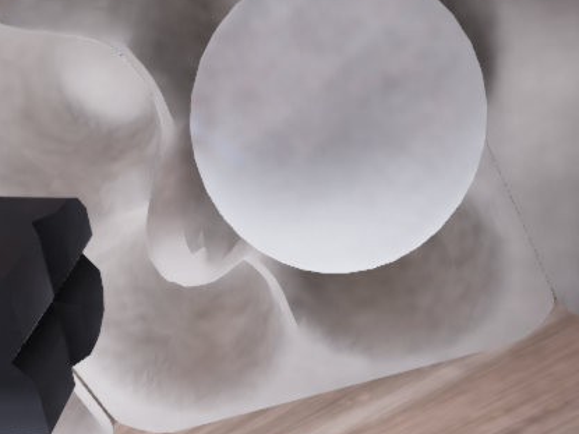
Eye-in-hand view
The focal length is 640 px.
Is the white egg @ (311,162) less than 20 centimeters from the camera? Yes.
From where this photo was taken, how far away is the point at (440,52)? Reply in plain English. The depth is 8 centimeters.
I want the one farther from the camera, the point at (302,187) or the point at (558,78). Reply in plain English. I think the point at (558,78).
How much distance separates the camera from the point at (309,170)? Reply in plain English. About 7 centimeters from the camera.
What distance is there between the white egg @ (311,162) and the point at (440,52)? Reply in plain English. Just about 2 centimeters.
